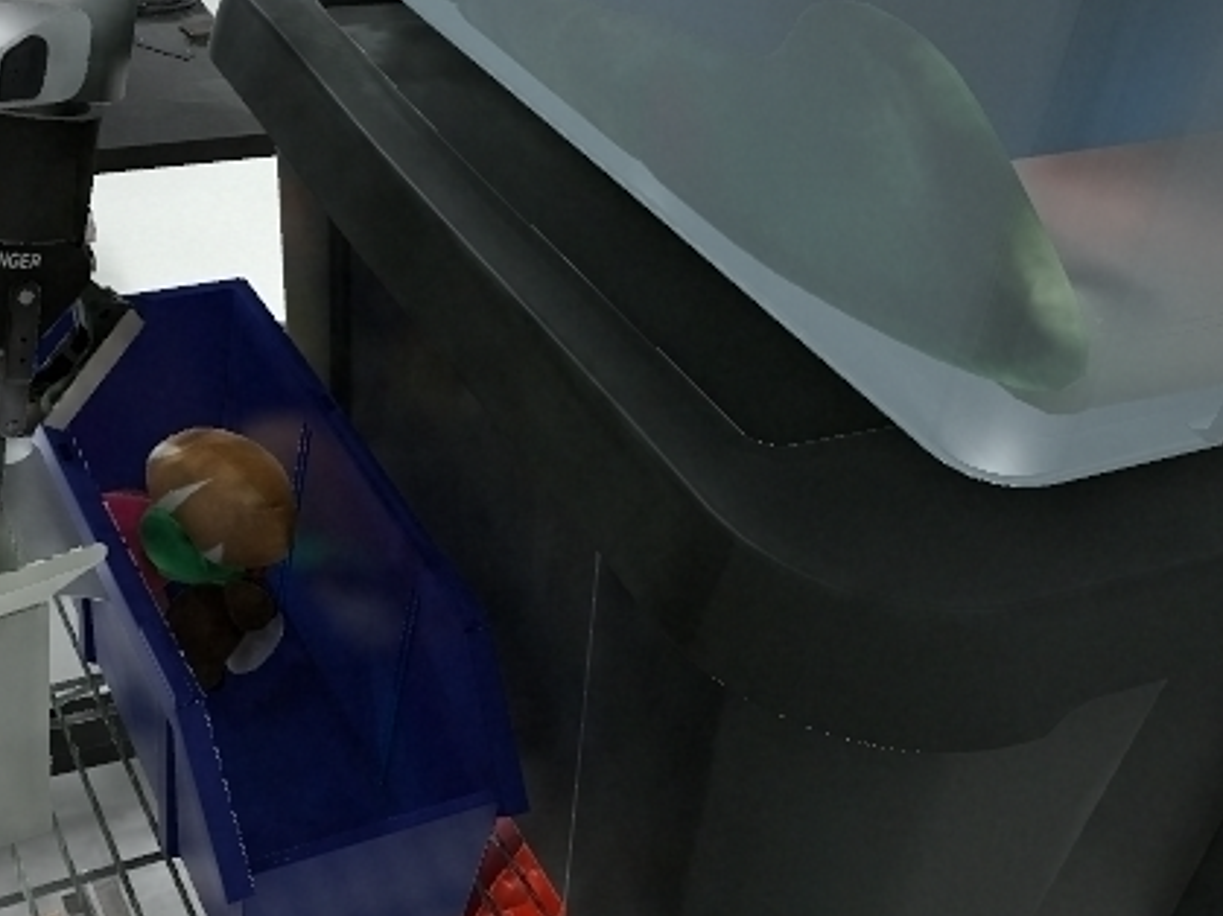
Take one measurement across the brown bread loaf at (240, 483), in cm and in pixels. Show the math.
Actual span ≈ 5.5 cm
Endpoints: (187, 534), (271, 455)
Span in pixels = √((271 − 187)² + (534 − 455)²) = 115 px
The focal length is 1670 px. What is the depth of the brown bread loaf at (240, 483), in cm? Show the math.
Depth = focal length × actual span ÷ span in pixels = 1670 × 5.5 ÷ 115 = 79.9 cm
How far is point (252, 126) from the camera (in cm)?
126.6
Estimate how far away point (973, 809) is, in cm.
52.8
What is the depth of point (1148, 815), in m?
0.635
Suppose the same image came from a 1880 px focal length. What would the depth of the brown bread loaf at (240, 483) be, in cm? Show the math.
Depth = focal length × actual span ÷ span in pixels = 1880 × 5.5 ÷ 115 = 89.9 cm
